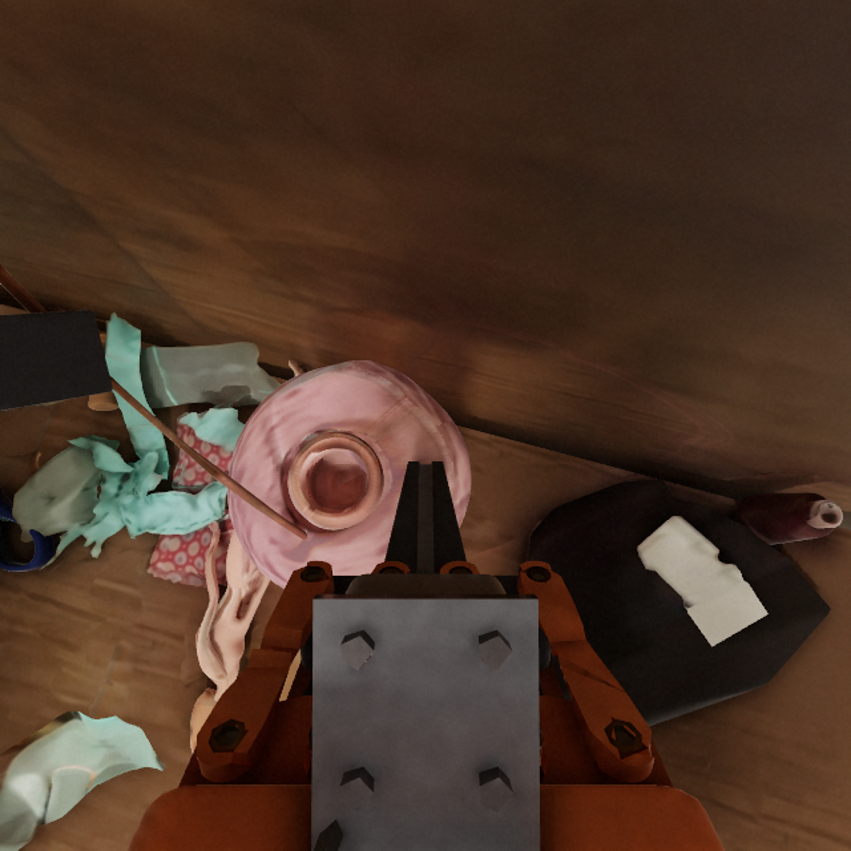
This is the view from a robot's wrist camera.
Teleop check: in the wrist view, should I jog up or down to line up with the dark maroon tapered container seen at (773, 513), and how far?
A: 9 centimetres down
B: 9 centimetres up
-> A
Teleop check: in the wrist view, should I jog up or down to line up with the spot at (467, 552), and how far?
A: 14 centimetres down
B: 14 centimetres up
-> A
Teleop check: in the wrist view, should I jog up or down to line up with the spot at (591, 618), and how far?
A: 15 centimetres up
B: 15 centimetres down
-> B
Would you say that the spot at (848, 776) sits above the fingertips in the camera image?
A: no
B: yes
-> A
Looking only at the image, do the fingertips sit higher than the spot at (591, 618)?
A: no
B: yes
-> B
